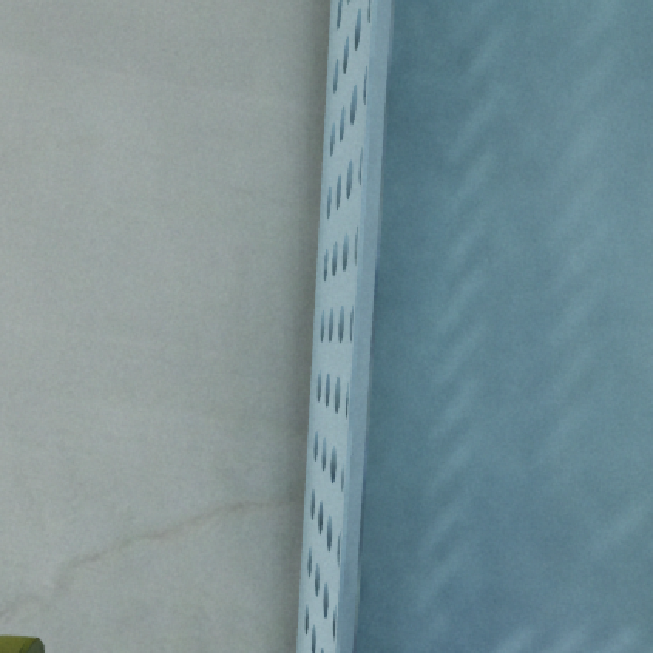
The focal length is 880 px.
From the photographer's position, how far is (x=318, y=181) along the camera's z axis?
24.4 centimetres

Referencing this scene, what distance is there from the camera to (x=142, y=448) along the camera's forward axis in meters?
0.23

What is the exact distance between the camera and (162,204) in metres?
0.24

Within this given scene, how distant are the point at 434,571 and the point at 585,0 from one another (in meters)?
0.16

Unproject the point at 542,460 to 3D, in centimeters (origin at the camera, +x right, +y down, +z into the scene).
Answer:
(6.0, 3.8, 25.2)

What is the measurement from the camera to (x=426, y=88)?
0.809 ft

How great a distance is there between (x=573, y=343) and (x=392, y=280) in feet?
0.18

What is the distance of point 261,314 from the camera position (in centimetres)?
24.1

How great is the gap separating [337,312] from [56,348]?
0.08 metres

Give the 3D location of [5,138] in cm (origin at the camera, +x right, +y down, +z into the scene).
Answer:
(-8.3, -4.9, 22.9)

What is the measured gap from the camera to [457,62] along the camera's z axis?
9.77 inches

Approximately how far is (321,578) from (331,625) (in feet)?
0.06

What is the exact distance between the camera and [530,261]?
0.25m

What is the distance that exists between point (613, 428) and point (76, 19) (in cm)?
18.3

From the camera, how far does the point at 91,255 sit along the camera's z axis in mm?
233

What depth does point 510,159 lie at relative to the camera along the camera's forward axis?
0.823 feet

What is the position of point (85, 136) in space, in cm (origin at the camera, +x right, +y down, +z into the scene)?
(-6.3, -4.9, 23.3)
